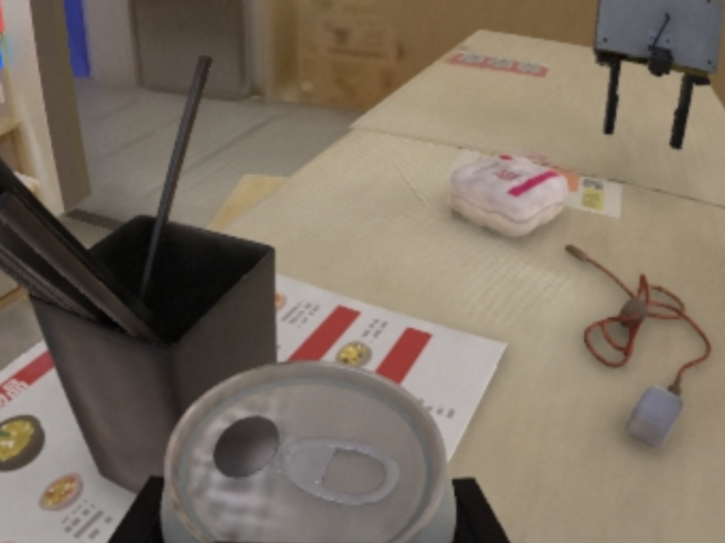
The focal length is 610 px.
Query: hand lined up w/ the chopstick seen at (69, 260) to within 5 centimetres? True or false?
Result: false
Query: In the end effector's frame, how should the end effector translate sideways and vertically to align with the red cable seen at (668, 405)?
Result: Move 21.9 centimetres to the right and 4.5 centimetres down.
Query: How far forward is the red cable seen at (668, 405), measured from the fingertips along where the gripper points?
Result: 18.1 centimetres in the pointing direction.
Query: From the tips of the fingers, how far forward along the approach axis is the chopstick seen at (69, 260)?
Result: Still 4.9 centimetres.
